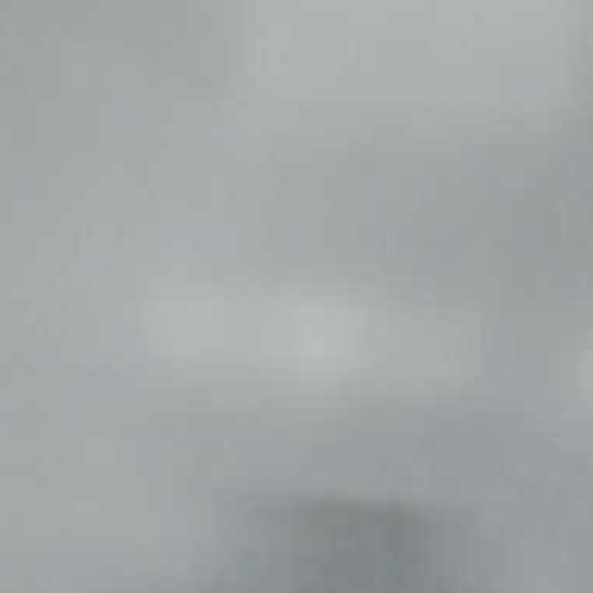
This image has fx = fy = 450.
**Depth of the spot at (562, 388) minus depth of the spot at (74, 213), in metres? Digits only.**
-0.021

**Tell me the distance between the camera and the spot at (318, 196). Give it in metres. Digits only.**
0.139

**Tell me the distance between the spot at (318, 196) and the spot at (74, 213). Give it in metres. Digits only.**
0.073

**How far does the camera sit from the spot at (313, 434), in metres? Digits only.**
0.129

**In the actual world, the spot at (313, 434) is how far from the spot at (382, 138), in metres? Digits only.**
0.091

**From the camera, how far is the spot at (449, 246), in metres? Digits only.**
0.133

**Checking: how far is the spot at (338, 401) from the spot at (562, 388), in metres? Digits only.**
0.067

